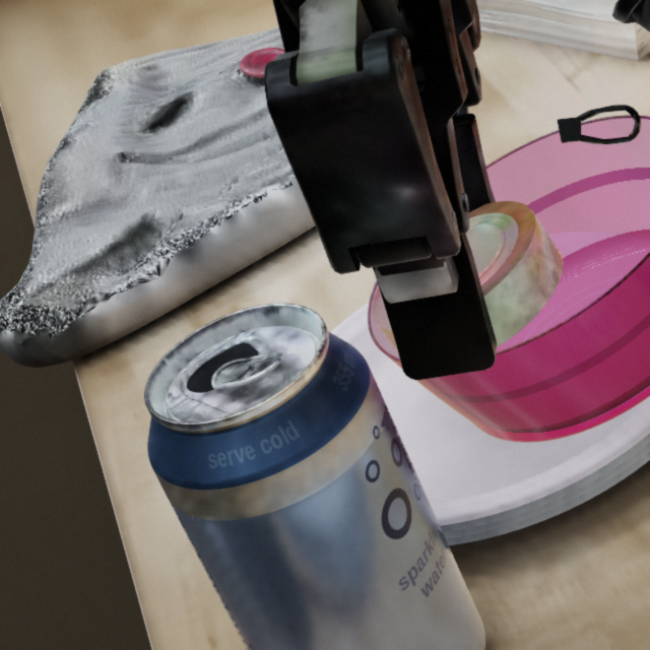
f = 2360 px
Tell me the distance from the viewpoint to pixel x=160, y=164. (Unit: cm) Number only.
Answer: 98.8
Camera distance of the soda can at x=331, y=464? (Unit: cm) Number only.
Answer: 62.7
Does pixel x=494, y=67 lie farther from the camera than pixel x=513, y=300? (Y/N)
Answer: Y
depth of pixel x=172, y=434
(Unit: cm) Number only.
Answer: 63.3
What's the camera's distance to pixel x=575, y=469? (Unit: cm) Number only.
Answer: 71.4
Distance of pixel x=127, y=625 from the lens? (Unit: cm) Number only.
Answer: 153.1
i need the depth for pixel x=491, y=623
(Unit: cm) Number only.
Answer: 70.9
